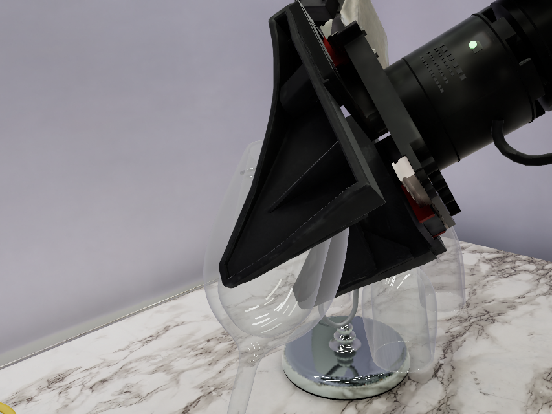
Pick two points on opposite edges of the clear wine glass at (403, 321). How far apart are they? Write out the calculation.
Actual size ≈ 6.7 cm
Edges: (365, 329), (437, 315)
Apparent size = √((437 - 365)² + (329 - 315)²) = 73 px
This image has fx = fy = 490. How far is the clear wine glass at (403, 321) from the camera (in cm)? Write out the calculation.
Depth = focal length × actual size / apparent size = 490 × 6.7 / 73 = 45.0 cm
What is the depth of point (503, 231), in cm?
93.8
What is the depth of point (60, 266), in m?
0.677
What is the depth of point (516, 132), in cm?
87.9
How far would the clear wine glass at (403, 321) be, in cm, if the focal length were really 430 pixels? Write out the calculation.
Depth = focal length × actual size / apparent size = 430 × 6.7 / 73 = 39.5 cm
